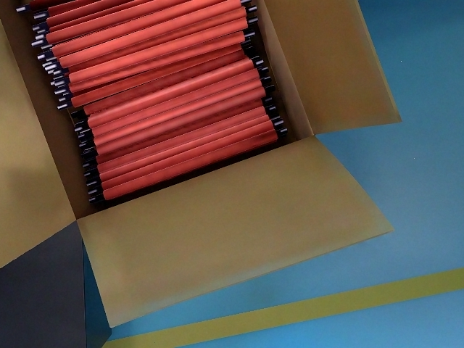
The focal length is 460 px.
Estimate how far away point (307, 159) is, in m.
0.490
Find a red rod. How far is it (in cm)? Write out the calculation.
Location: (156, 156)
Edges: (86, 183), (279, 114)
Size in the image = √((279 − 86)² + (183 − 114)²) = 205 px
True size ≈ 26.7 cm
Depth = focal length × true size / size in the image = 460 × 26.7 / 205 = 59.9 cm
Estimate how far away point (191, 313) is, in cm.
119.7
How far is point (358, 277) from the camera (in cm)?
116.3
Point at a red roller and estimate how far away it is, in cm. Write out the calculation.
Location: (229, 81)
Edges: (79, 138), (268, 69)
Size in the image = √((268 − 79)² + (138 − 69)²) = 201 px
True size ≈ 26.7 cm
Depth = focal length × true size / size in the image = 460 × 26.7 / 201 = 61.1 cm
